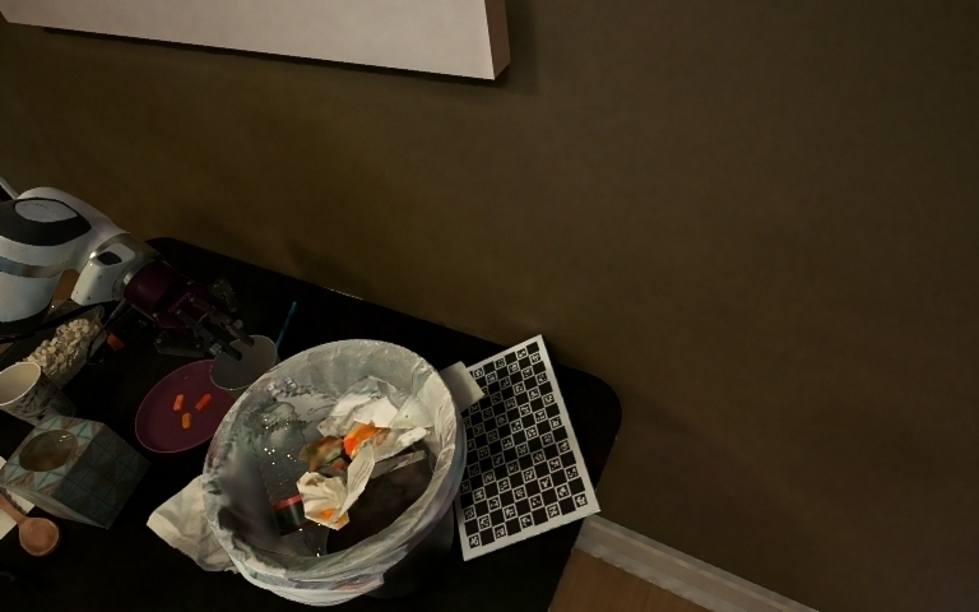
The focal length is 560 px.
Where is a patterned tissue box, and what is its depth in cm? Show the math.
Position in the image: (102, 467)
Opposite edges: (46, 511), (104, 423)
Size in pixels = √((104 − 46)² + (511 − 423)²) = 105 px
Physical size ≈ 16.7 cm
Distance = focal length × physical size / size in pixels = 560 × 16.7 / 105 = 89.1 cm
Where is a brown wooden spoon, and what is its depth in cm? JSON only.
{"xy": [43, 531], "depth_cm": 87.1}
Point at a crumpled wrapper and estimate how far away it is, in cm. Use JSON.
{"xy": [329, 446], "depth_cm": 67.1}
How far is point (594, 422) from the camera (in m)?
0.881
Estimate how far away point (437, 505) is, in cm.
54.8
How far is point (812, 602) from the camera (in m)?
1.171
